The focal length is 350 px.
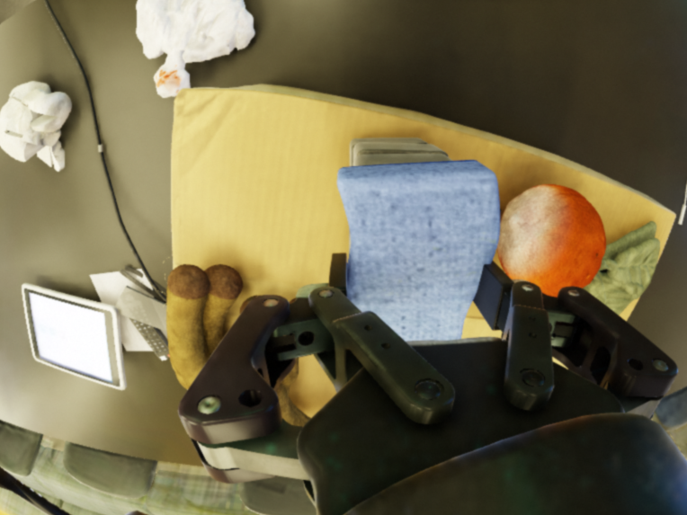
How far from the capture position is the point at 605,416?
3.6cm

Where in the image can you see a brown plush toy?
(192,302)

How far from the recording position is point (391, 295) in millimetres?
156

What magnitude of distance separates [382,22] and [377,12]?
17 millimetres

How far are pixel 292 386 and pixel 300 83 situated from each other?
37.9 cm

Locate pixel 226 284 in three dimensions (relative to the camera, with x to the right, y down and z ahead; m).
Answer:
(-0.084, 0.019, 0.243)

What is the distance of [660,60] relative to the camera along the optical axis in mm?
384

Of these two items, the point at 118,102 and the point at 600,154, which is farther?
the point at 600,154

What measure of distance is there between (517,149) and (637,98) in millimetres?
479

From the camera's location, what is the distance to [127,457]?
38.51 inches

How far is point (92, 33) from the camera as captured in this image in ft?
1.224

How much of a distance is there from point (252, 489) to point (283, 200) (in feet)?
3.313

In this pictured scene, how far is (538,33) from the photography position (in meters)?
0.394

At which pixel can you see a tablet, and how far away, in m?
(82, 324), 0.563 m

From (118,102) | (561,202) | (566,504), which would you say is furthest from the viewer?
(118,102)

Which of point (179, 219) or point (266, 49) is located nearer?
point (179, 219)

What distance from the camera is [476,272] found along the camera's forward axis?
0.148 m

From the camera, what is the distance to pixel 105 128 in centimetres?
44.8

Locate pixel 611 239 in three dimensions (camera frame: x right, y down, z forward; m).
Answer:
(0.250, -0.017, 0.262)

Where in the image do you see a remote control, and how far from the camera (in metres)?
[163, 350], 0.630 metres
